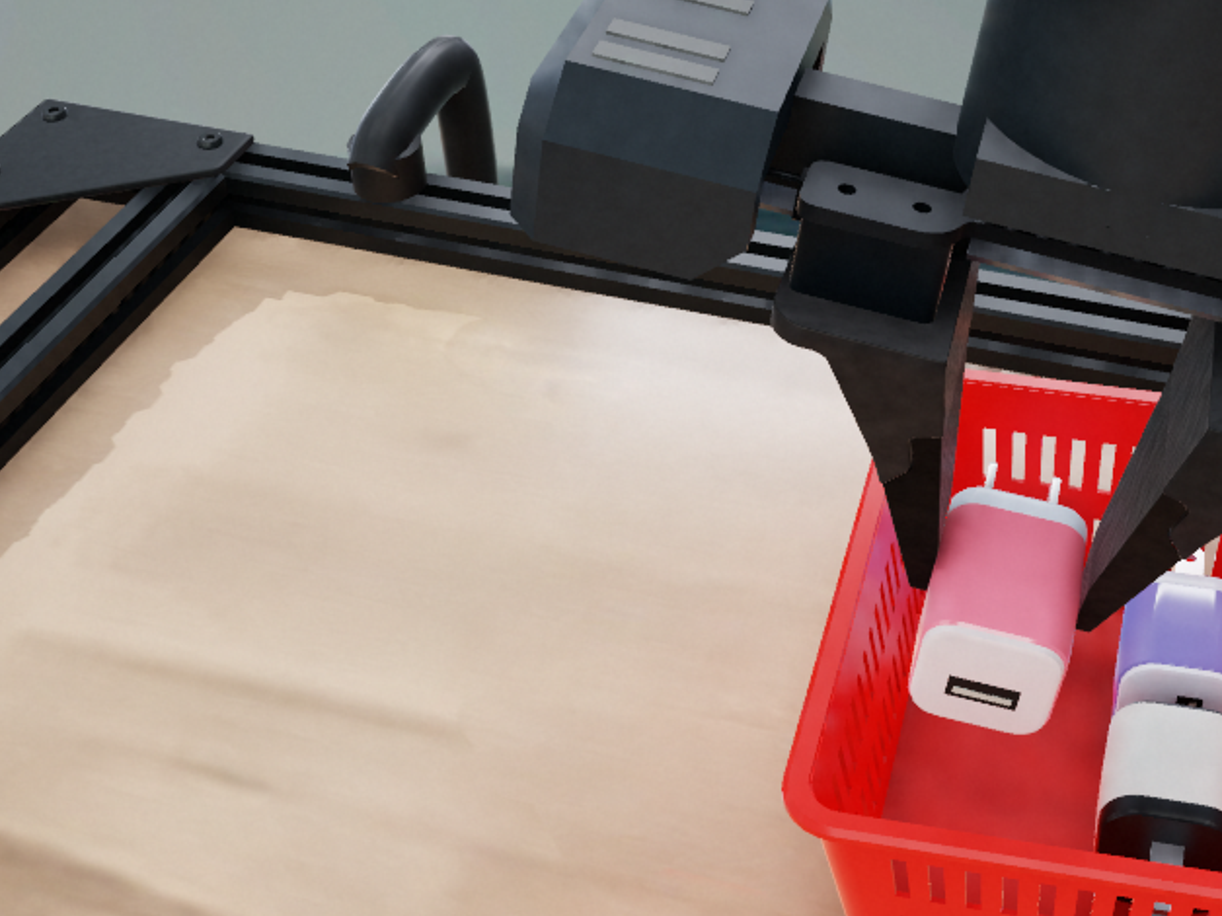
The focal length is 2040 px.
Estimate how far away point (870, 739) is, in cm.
43.2
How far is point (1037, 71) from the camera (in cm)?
29.4
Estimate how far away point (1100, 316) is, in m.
0.557
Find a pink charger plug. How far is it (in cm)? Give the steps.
Position in the image: (1006, 644)
Endpoints: (974, 724), (1029, 497)
Size in pixels = √((1029 − 974)² + (724 − 497)²) = 234 px
Actual size ≈ 4.3 cm
Distance from the camera = focal length × actual size ÷ size in pixels = 2040 × 4.3 ÷ 234 = 37.5 cm
